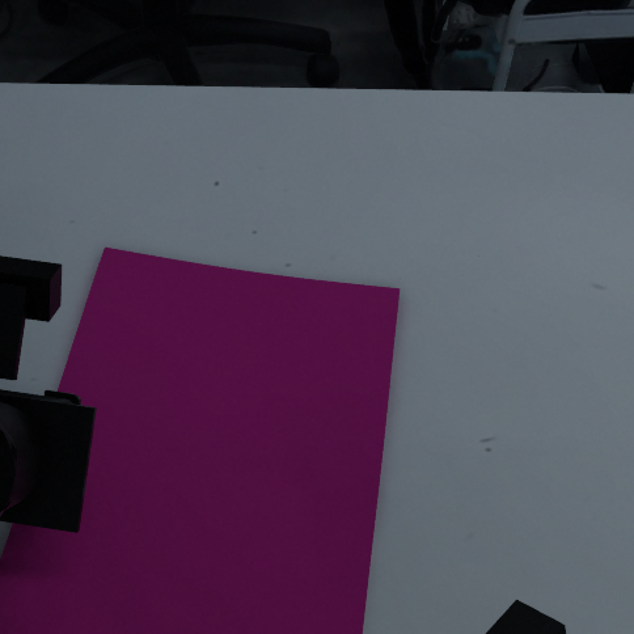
**Question:** Give the depth of the magenta paper sheet at column 187, row 370 relative to the camera.
1) 755 millimeters
2) 3130 millimeters
3) 1538 millimeters
4) 371 millimeters
**Answer:** 1

**Question:** What's the depth of pixel column 493, row 574 in this frame?
1) 65 millimeters
2) 310 millimeters
3) 142 millimeters
4) 679 millimeters
**Answer:** 4

**Question:** I'd like the distance from the camera to pixel column 252, row 197.
1) 866 millimeters
2) 401 millimeters
**Answer:** 1

